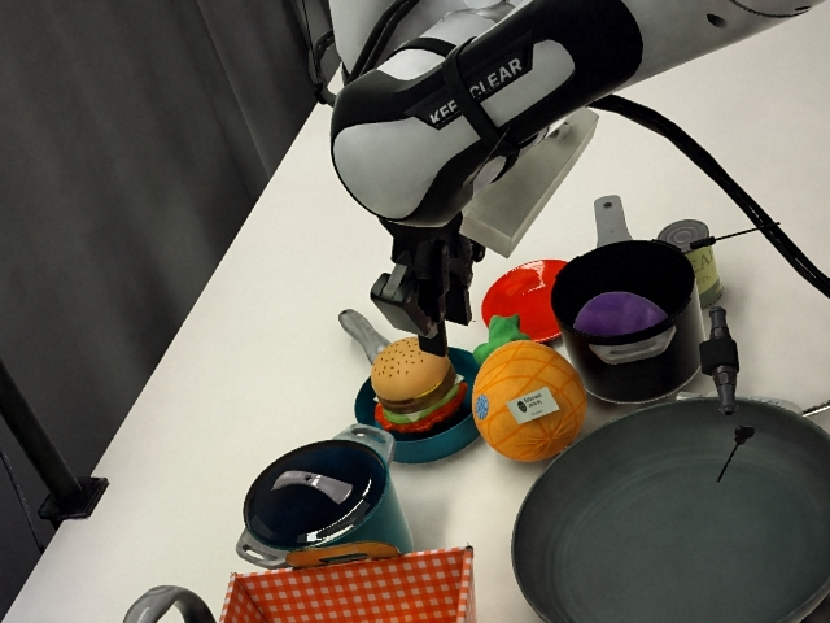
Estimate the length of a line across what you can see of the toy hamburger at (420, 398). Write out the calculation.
Real size ≈ 7.8 cm
Endpoints: (414, 336), (424, 432)
Apparent size = √((424 − 414)² + (432 − 336)²) = 97 px
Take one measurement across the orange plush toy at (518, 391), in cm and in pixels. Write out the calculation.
Real size ≈ 8.4 cm
Endpoints: (479, 430), (557, 353)
Apparent size = √((557 − 479)² + (430 − 353)²) = 110 px
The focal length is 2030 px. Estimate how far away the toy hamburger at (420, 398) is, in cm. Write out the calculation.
Distance = focal length × real size ÷ apparent size = 2030 × 7.8 ÷ 97 = 163.2 cm
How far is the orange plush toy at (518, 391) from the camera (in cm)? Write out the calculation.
Distance = focal length × real size ÷ apparent size = 2030 × 8.4 ÷ 110 = 155.0 cm
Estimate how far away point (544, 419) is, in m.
1.530
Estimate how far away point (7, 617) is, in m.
1.617
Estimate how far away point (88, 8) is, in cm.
259.6
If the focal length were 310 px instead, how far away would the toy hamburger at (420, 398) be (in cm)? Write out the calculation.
Distance = focal length × real size ÷ apparent size = 310 × 7.8 ÷ 97 = 24.9 cm
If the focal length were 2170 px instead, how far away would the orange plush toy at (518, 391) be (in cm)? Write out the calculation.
Distance = focal length × real size ÷ apparent size = 2170 × 8.4 ÷ 110 = 165.7 cm
